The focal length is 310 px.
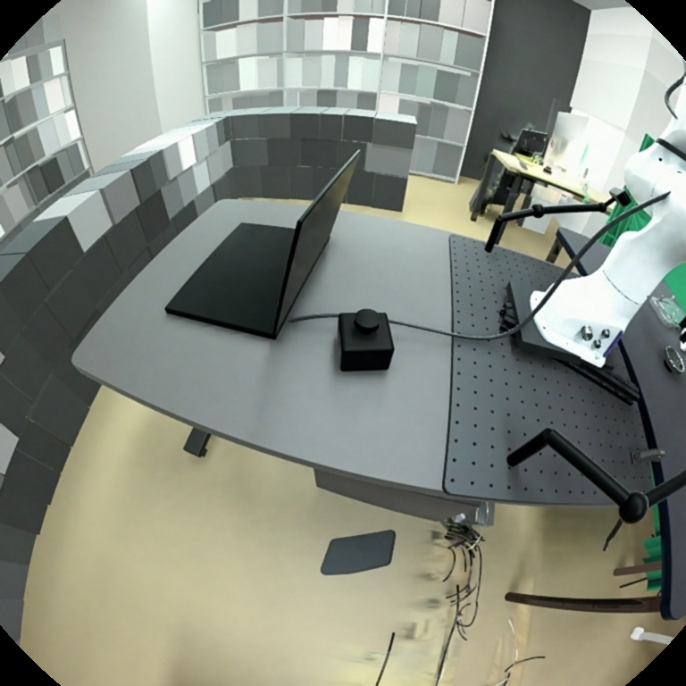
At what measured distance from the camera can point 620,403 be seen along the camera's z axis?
44.1 cm

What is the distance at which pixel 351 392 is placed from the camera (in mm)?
462

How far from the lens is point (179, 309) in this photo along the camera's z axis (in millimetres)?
532

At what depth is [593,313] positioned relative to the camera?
41.6 cm

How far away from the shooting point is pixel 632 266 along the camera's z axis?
13.14 inches

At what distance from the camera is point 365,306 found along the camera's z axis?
0.580 m

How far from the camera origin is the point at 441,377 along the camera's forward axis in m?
0.486

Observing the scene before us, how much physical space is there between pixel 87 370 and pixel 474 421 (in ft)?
2.299

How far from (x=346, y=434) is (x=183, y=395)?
264 millimetres

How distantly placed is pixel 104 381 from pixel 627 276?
3.098ft

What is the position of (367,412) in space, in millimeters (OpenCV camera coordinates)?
(36, 102, 442)

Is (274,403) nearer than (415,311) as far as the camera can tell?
Yes

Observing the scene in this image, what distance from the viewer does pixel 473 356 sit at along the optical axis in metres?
0.500

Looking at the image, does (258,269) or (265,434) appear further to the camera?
(258,269)

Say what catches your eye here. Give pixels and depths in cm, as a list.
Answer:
- black button box [364,335]: 45.8 cm
- open laptop [266,276]: 59.8 cm

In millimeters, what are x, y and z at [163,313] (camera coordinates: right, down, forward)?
(-364, -59, 547)

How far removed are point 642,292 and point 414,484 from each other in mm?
503

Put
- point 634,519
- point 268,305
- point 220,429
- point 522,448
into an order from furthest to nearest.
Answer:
point 268,305 > point 220,429 > point 522,448 > point 634,519
